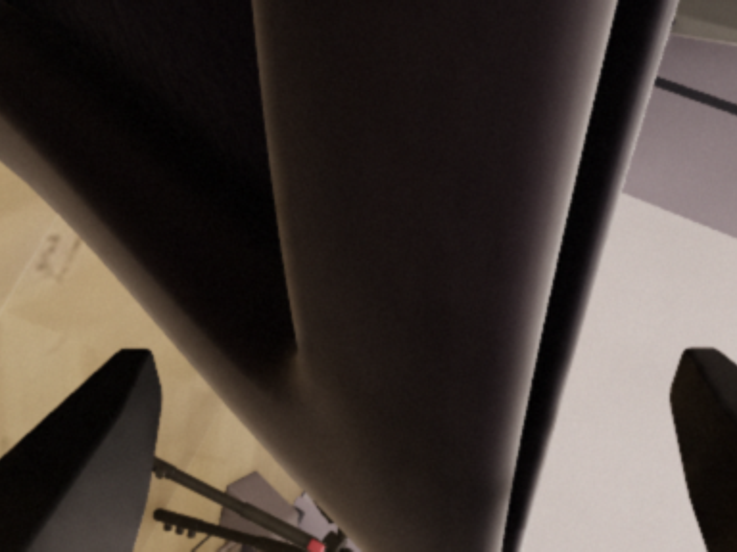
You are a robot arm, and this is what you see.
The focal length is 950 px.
Input: Where along the depth axis is the tripod at [302, 541], counting from the camera (meters)?
Output: approximately 1.690 metres
Input: what depth is the spot at [164, 309] at
(Unit: meters)
Output: approximately 0.171 metres
Input: How far off is the spot at [356, 94] from whoever took this picture (meters)?
Output: approximately 0.074 metres
Input: If I'm looking through this camera, how far away is the spot at [492, 321] (meters)?
Output: approximately 0.081 metres
Input: I'd like the distance from the camera to the spot at [557, 165]. (Unit: meters)
Output: approximately 0.068 metres
Input: Work out how far the spot at [501, 361] is from the camera's viewpoint. (Unit: meters)
Output: approximately 0.085 metres
